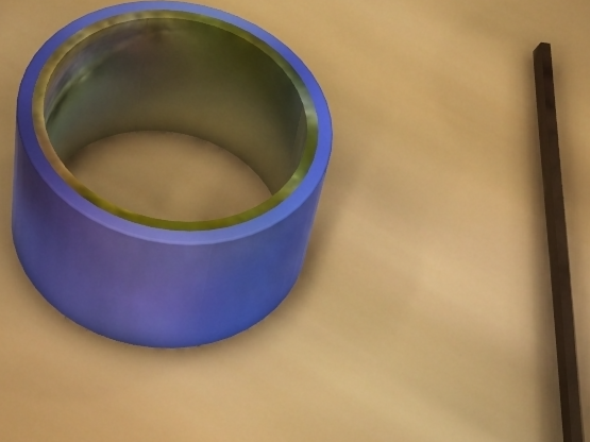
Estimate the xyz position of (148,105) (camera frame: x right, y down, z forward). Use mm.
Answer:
(-43, -34, 585)

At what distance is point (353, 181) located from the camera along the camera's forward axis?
0.594m

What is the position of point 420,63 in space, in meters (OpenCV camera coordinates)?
(0.039, -0.049, 0.627)

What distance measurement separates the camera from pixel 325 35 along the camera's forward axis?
0.628 meters

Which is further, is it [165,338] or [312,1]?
[312,1]

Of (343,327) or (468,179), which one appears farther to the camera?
(468,179)

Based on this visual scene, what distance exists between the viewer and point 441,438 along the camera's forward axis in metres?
0.544

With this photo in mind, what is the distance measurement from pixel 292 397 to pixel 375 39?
0.138 m

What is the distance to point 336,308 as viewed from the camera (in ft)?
1.855

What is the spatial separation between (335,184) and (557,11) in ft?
0.357

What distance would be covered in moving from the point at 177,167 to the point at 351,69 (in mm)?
69

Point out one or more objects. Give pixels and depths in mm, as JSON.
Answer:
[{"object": "thin dark rod", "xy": [563, 313], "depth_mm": 561}, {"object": "blue tape roll", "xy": [245, 260], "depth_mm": 524}]

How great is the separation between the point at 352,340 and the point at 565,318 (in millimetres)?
60

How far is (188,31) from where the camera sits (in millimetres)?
559

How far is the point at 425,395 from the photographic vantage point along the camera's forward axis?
552 millimetres

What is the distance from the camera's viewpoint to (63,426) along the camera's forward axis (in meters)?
0.530

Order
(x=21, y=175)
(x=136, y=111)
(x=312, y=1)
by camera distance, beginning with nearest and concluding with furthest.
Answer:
(x=21, y=175) → (x=136, y=111) → (x=312, y=1)

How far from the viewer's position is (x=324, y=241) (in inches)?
22.80
